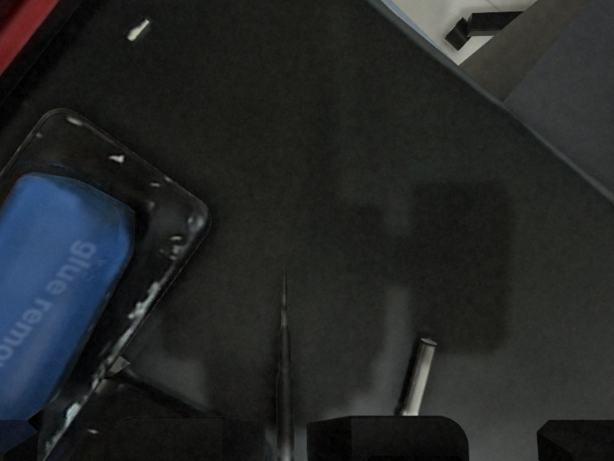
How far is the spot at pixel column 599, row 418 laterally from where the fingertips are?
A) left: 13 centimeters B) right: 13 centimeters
B)
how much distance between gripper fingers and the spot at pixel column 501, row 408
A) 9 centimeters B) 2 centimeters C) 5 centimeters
A)
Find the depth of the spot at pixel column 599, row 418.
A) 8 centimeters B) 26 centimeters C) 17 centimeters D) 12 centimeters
C)
